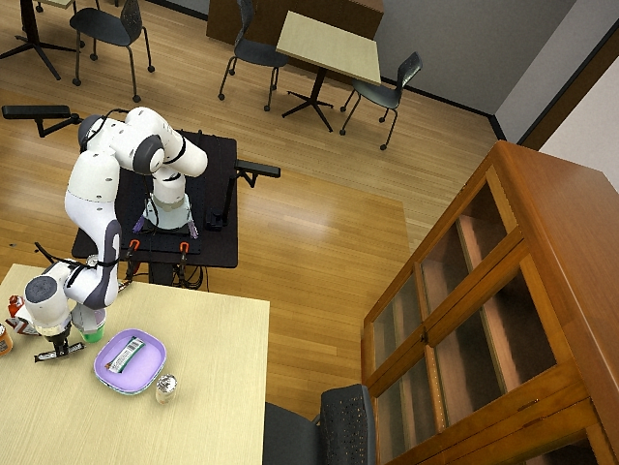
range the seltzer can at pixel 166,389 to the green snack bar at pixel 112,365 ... 0.7 feet.
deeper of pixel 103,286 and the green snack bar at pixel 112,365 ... The green snack bar at pixel 112,365.
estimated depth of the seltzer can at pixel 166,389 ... 3.8 feet.
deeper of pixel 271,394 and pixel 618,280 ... Pixel 271,394.
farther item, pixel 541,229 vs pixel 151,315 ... Pixel 151,315.
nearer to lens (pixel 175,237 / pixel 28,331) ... Pixel 28,331.
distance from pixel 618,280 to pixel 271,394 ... 5.2 feet.
